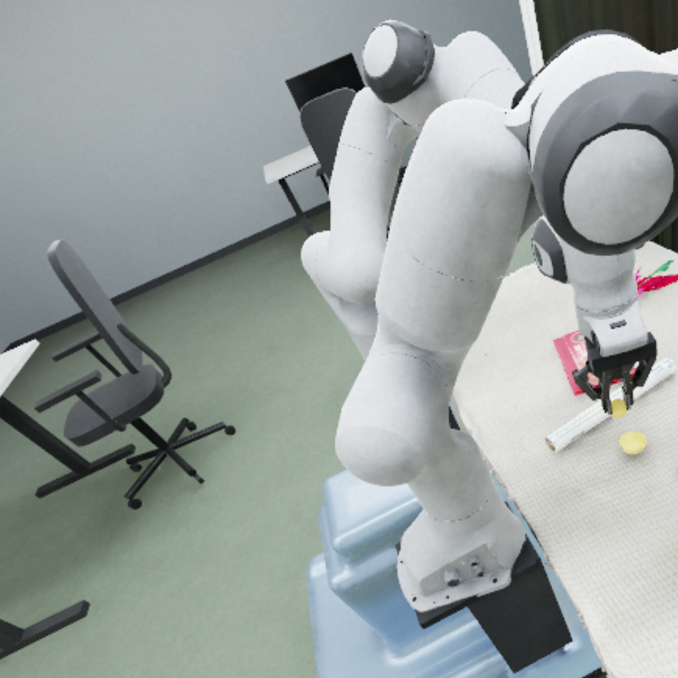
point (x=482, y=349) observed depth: 120.1 centimeters
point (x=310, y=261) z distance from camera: 104.1 centimeters
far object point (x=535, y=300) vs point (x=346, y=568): point (x=535, y=300)
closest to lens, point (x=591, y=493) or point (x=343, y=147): point (x=591, y=493)
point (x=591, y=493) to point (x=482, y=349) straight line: 56.4 centimeters
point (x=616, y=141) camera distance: 27.5 centimeters
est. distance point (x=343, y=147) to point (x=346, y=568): 75.8 centimeters
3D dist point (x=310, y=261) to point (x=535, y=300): 62.5 centimeters
